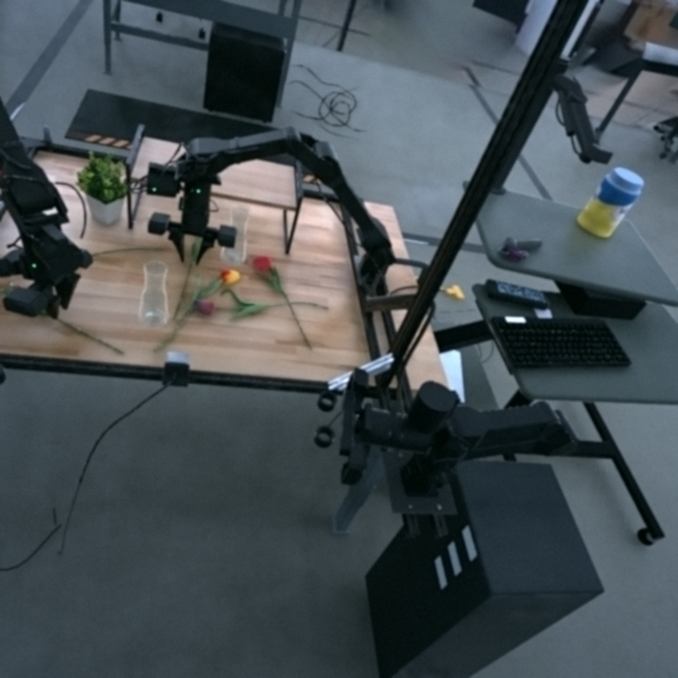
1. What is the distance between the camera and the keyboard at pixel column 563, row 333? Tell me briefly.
Estimated at 1.36 metres.
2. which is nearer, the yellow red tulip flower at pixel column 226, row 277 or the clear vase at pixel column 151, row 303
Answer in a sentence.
The closer one is the clear vase.
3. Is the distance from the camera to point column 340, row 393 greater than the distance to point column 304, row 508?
no
